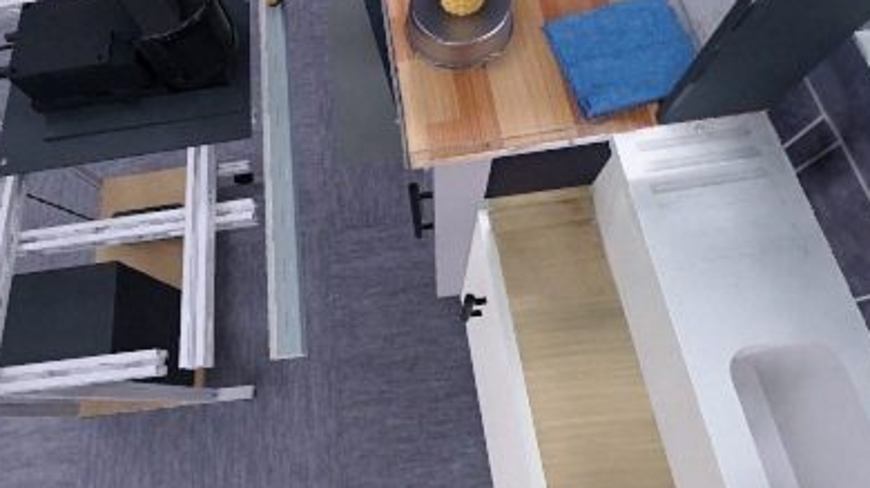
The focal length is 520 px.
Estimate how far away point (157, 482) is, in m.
0.934
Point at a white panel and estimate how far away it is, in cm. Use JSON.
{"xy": [527, 462], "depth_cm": 44.9}
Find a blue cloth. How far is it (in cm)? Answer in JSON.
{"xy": [632, 70], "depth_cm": 43.9}
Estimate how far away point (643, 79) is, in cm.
43.1
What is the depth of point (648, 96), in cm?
42.4
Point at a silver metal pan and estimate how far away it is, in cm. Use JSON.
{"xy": [494, 25], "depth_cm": 44.8}
